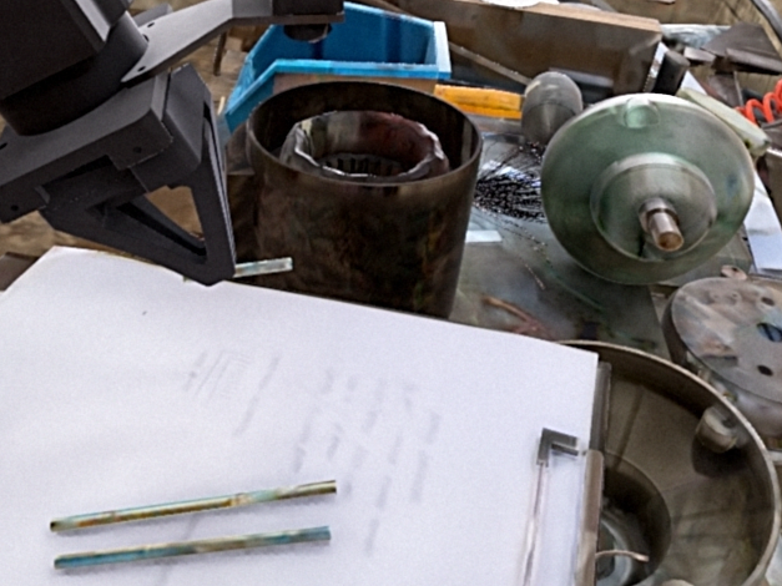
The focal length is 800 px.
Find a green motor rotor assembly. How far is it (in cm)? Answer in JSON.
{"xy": [642, 197], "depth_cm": 54.8}
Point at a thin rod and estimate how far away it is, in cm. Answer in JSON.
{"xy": [182, 551], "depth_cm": 30.4}
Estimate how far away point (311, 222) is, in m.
0.478
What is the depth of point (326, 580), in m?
0.298
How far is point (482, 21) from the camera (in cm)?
87.4
